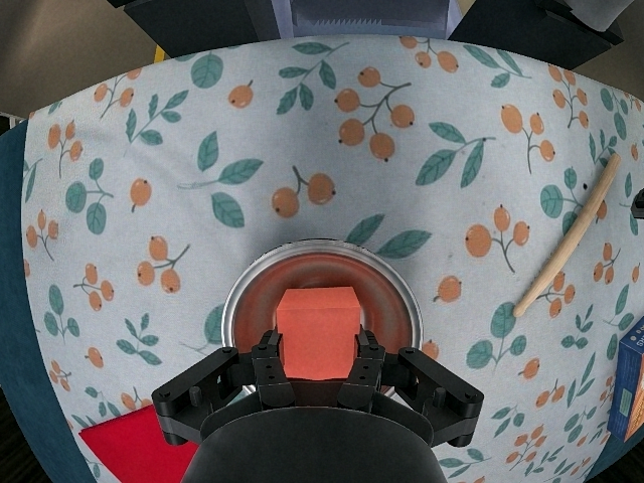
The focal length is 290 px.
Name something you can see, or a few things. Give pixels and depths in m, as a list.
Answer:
- wooden stick (574, 238): 0.210 m

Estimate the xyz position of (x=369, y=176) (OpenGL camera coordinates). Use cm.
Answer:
(3.7, 5.0, -22.1)

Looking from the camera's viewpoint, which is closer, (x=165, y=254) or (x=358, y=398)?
(x=358, y=398)

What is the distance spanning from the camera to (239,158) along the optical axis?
22.1 centimetres

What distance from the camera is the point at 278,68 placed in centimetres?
21.4

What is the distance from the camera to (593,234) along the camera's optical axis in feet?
0.735

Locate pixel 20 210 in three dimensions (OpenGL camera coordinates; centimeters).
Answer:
(-37.8, 3.8, -22.8)

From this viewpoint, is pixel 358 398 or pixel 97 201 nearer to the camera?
pixel 358 398

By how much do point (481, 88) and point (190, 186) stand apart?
0.269 metres

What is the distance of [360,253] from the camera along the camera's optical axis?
6.78 inches

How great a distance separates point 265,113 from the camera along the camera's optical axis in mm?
218

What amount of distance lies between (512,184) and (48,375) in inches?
23.12

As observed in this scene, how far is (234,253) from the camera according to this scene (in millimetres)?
226

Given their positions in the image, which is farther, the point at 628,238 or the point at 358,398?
the point at 628,238

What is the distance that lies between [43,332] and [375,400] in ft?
1.305

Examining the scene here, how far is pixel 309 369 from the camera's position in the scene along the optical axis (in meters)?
0.174

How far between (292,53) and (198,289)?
0.214 m

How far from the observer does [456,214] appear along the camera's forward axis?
0.223m
